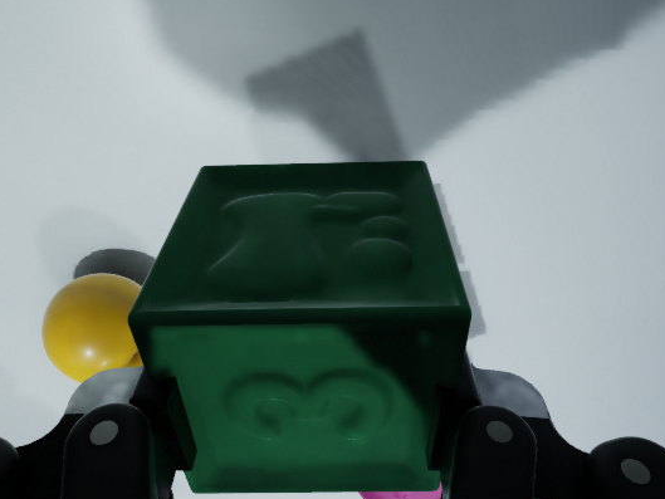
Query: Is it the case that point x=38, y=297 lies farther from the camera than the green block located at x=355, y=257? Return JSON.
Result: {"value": true}
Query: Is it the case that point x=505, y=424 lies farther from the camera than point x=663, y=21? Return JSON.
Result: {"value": false}
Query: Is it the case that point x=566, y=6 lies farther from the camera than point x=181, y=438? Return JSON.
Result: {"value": true}
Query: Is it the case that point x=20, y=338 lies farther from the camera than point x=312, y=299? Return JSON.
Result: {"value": true}
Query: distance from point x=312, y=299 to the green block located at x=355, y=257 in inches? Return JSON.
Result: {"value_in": 0.5}
